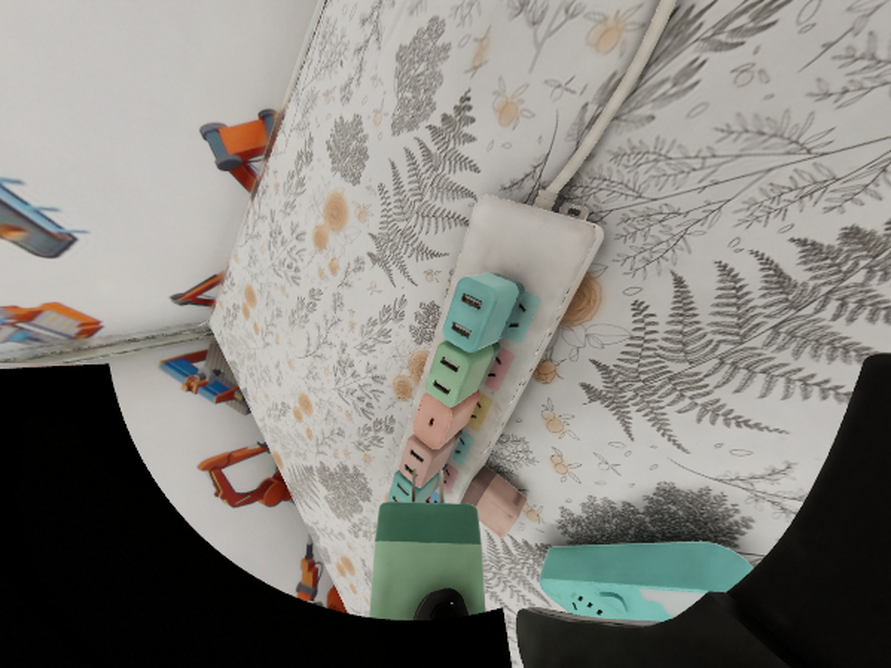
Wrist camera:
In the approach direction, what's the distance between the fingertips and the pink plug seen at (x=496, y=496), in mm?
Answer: 152 mm
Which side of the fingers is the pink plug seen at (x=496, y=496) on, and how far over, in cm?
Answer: Right by 6.5 cm
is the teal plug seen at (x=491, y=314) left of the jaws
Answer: No
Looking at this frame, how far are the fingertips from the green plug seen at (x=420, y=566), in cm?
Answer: 1.2 cm
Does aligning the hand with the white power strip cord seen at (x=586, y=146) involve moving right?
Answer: Yes
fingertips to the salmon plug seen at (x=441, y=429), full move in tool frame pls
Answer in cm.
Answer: Right by 1.5 cm / up by 1.9 cm / forward by 11.3 cm
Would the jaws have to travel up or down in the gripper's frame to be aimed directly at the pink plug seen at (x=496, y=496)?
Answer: Down
